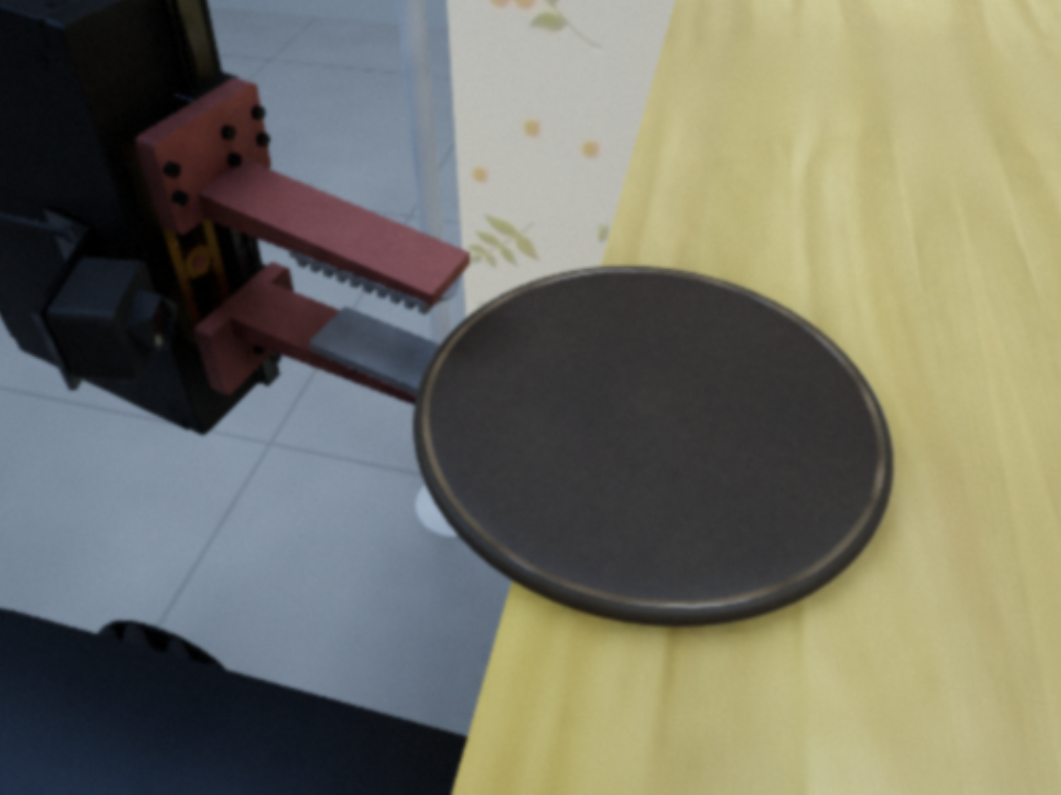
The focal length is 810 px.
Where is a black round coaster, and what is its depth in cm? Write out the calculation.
Position in the image: (755, 418)
Edges: (415, 446), (892, 446)
Apparent span = 892 - 415 = 477 px
Actual span ~ 10.7 cm
Depth = focal length * actual span / apparent span = 810 * 10.7 / 477 = 18.2 cm
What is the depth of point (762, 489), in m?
0.17
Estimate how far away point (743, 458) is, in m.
0.18
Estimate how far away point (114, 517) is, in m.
1.08
